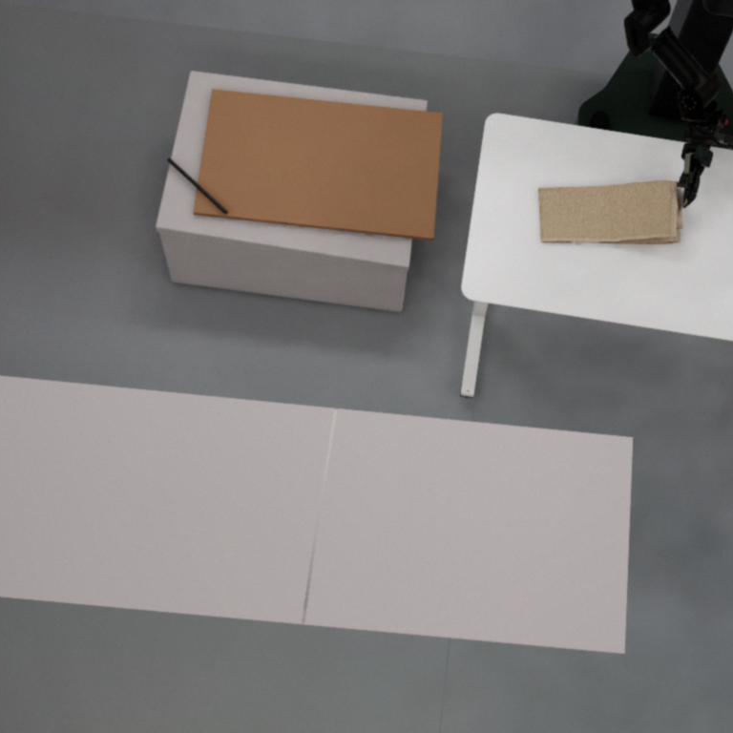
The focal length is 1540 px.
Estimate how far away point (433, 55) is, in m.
5.41
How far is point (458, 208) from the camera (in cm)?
520.0
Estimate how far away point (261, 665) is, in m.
4.61
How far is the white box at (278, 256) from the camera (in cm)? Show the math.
Physical size: about 81.0 cm
Edge pixels: (157, 218), (403, 295)
Size in pixels = sqrt((403 - 157)^2 + (295 - 218)^2) = 258 px
Distance from the camera = focal length * physical size / size in pixels = 1540 * 81.0 / 258 = 483.5 cm
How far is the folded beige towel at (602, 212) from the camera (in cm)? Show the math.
Physical size: about 39.7 cm
Edge pixels: (539, 212), (682, 212)
Size in pixels = 682 - 539 = 143 px
Distance from the camera = focal length * physical size / size in pixels = 1540 * 39.7 / 143 = 427.5 cm
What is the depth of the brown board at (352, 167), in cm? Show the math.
Physical size: about 73.3 cm
Edge pixels: (202, 152), (438, 176)
Size in pixels = sqrt((438 - 202)^2 + (176 - 152)^2) = 237 px
Distance from the camera = focal length * physical size / size in pixels = 1540 * 73.3 / 237 = 476.3 cm
